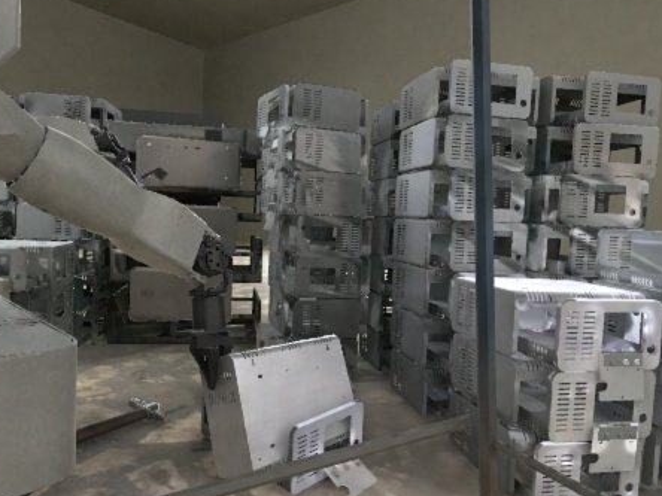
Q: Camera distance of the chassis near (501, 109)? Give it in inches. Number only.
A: 39.4
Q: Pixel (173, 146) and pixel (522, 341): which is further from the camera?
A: pixel (173, 146)
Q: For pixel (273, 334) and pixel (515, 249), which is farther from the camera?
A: pixel (273, 334)
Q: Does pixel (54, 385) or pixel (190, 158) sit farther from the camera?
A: pixel (190, 158)
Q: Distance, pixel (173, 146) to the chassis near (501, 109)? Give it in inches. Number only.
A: 35.5
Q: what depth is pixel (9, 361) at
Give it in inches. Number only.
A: 21.3
